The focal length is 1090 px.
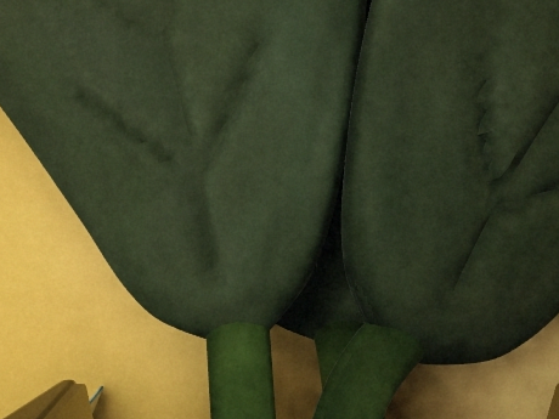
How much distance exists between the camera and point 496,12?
0.11 meters

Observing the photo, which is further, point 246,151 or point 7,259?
point 7,259

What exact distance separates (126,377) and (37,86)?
5.9cm

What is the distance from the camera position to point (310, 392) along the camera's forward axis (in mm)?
157

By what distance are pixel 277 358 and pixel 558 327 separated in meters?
0.04

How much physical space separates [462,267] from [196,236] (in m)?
0.03

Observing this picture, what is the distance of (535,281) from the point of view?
0.380 ft

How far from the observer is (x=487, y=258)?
114mm

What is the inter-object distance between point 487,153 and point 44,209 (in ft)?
0.24

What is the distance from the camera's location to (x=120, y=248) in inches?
4.73

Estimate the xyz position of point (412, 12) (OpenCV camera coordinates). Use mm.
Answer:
(13, -19, 106)

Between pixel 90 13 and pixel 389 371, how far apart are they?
4.9 centimetres

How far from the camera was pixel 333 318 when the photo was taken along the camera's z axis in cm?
13.2

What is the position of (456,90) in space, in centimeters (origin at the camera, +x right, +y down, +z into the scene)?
(1.8, -1.2, 10.9)

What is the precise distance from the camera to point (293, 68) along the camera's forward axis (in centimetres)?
11.2

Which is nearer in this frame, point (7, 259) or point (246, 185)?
point (246, 185)

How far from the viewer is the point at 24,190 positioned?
0.16 meters

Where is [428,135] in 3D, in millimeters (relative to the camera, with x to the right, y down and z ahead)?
(15, -7, 109)

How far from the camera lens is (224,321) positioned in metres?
0.12
